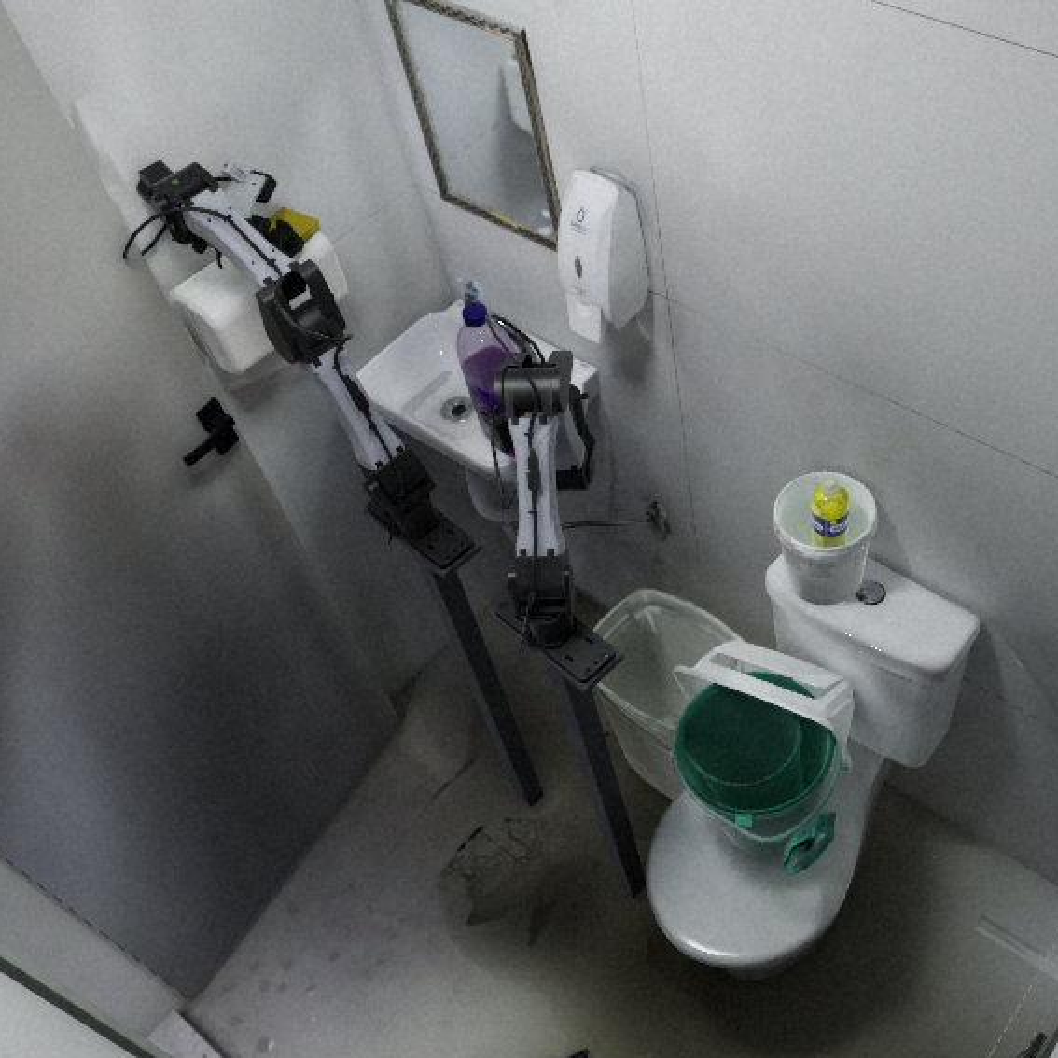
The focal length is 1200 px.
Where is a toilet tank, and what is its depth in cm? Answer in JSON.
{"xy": [890, 614], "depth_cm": 200.0}
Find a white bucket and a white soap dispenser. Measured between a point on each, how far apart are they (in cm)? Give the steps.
White bucket: at (808, 573), depth: about 194.7 cm
White soap dispenser: at (588, 265), depth: about 184.9 cm
Offset in the image plane: about 58.8 cm
Depth offset = 194.7 - 184.9 = 9.8 cm
Total distance = sqrt(offset in the image plane^2 + depth offset^2) = sqrt(58.8^2 + 9.8^2) = 59.6 cm
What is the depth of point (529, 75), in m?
1.783
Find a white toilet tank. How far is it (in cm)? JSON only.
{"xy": [890, 706], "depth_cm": 208.0}
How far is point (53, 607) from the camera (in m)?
1.824
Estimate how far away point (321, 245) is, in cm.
194.8
